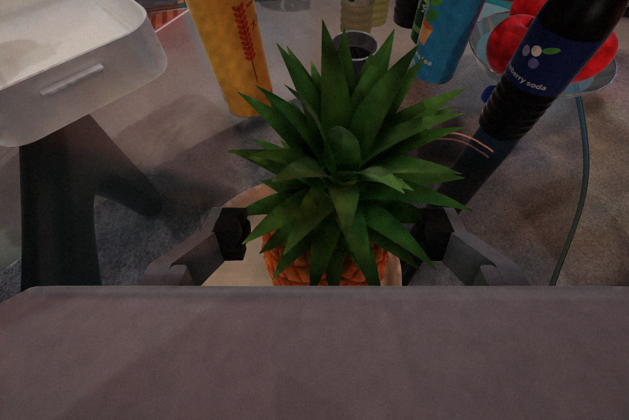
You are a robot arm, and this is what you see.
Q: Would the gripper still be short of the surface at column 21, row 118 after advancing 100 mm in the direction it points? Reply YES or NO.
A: YES.
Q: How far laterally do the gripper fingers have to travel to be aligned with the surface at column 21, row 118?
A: 0.360 m to the left.
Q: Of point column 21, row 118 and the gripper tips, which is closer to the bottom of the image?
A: The gripper tips.
